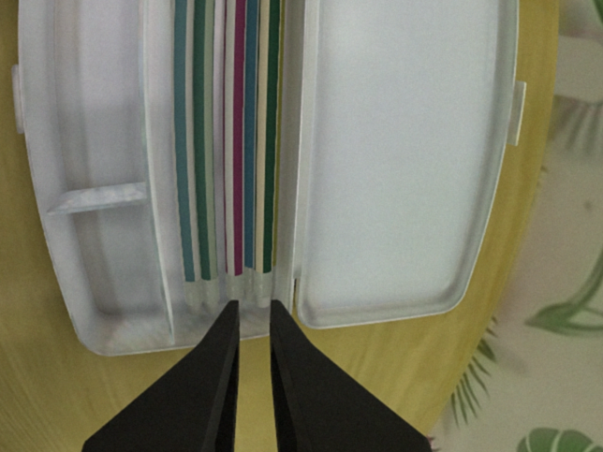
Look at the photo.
<question>How far are the gripper fingertips from the magenta pencil located at (x=231, y=244)? (Unit: centimeters) Answer in a sentence.</question>
<answer>Distance from the claw tips to the magenta pencil located at (x=231, y=244) is estimated at 3.1cm.</answer>
<question>Is the white pencil case located at (x=404, y=215) positioned less than 4cm from the arm's fingertips?</question>
<answer>no</answer>
<question>Determine whether the gripper is lined up with the medium green pencil located at (x=205, y=207) to a tolerance of 2cm.</question>
<answer>no</answer>
<question>Left or right: which way must the jaws travel to line up with the teal blue pencil located at (x=188, y=226)? Answer in a sentence.</question>
<answer>To line up with the teal blue pencil located at (x=188, y=226), the gripper must shift left.</answer>
<question>I wonder which is closer to the gripper fingertips, the dark green pencil located at (x=268, y=118) or the blue pencil located at (x=250, y=234). Answer in a sentence.</question>
<answer>Checking the dark green pencil located at (x=268, y=118) against the blue pencil located at (x=250, y=234), the one nearer my gripper is the blue pencil.</answer>
<question>State whether pixel (x=120, y=53) appears left or right of the gripper. Answer in a sentence.</question>
<answer>To bring the tool in line with pixel (x=120, y=53), nudge it left.</answer>
